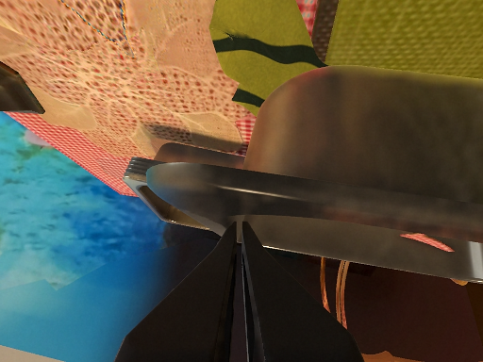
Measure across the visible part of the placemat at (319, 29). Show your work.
True span ≈ 1.6 cm
Edges: (313, 28), (332, 31)
Span in the image = √((332 - 313)² + (31 - 28)²) = 19 px
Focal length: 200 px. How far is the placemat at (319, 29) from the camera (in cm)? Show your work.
Distance from the camera = focal length · true span / span in the image = 200 · 1.6 / 19 = 16.8 cm
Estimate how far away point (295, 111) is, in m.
0.066
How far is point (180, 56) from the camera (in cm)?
21.8
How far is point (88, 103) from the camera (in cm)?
31.1
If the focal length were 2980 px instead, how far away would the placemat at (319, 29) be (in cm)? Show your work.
Distance from the camera = focal length · true span / span in the image = 2980 · 1.6 / 19 = 250.9 cm
